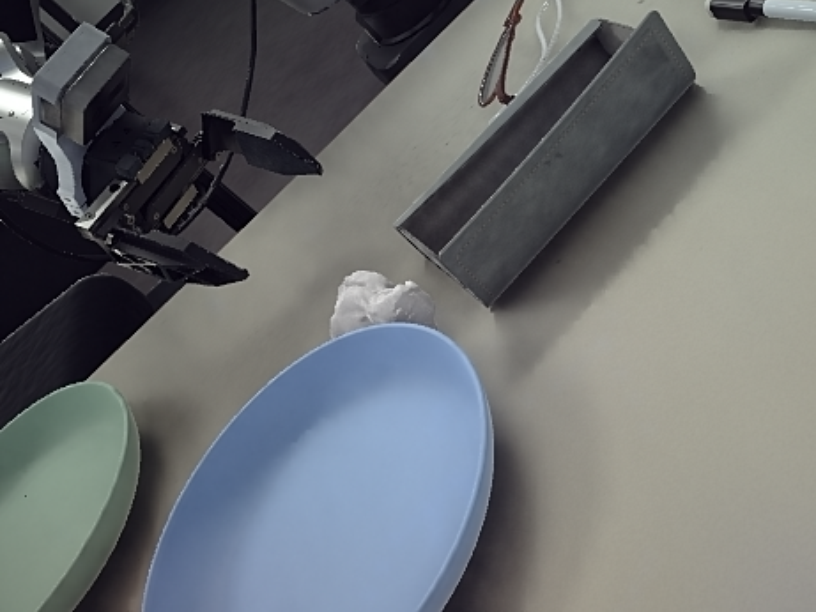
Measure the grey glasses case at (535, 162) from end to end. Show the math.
Real size ~ 15.6 cm
Edge pixels: (439, 267), (665, 21)
Size in the image = sqrt((665 - 439)**2 + (267 - 21)**2) = 334 px
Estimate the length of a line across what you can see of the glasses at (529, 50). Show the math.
Real size ~ 3.0 cm
Edge pixels: (501, 36), (546, 59)
Size in the image = sqrt((546 - 501)**2 + (59 - 36)**2) = 51 px
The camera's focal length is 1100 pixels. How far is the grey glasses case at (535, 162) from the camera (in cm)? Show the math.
Distance = focal length * real size / size in the image = 1100 * 15.6 / 334 = 51.4 cm
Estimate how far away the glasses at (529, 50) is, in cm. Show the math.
Distance = focal length * real size / size in the image = 1100 * 3.0 / 51 = 64.7 cm
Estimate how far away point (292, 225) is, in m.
0.699
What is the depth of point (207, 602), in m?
0.510
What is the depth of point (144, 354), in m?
0.710
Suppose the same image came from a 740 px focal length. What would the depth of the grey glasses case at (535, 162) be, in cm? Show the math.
Distance = focal length * real size / size in the image = 740 * 15.6 / 334 = 34.6 cm
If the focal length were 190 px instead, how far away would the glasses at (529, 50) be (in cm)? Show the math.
Distance = focal length * real size / size in the image = 190 * 3.0 / 51 = 11.2 cm
